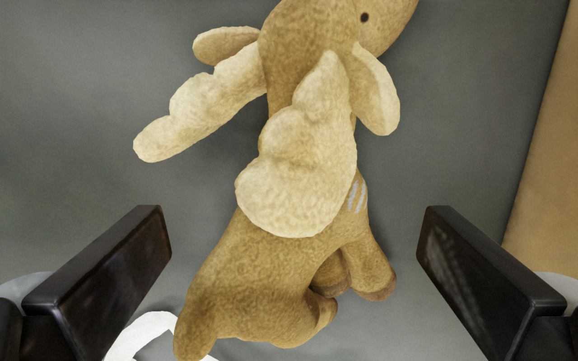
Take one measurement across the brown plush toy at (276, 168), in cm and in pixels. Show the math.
True size ≈ 13.5 cm
Edge pixels: (276, 5), (276, 346)
Apparent size = 346 - 5 = 341 px
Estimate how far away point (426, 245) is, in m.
0.078
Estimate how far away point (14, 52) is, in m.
0.131
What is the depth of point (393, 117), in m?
0.080
